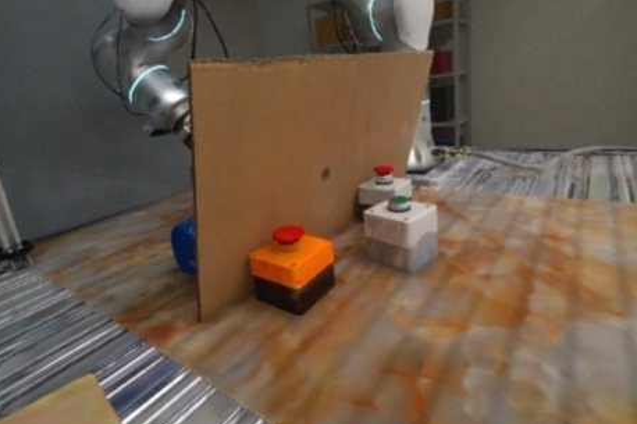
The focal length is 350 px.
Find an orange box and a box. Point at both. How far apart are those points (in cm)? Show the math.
Orange box: pixel (308, 264), depth: about 39.6 cm
Box: pixel (394, 237), depth: about 44.9 cm
Offset in the image plane: about 11.6 cm
Depth offset = 44.9 - 39.6 = 5.3 cm
Straight-line distance = sqrt(offset in the image plane^2 + depth offset^2) = sqrt(11.6^2 + 5.3^2) = 12.8 cm
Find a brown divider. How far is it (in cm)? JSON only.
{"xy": [255, 145], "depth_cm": 37.8}
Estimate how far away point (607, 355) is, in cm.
29.3
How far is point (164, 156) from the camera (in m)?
1.000
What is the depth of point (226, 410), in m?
0.291
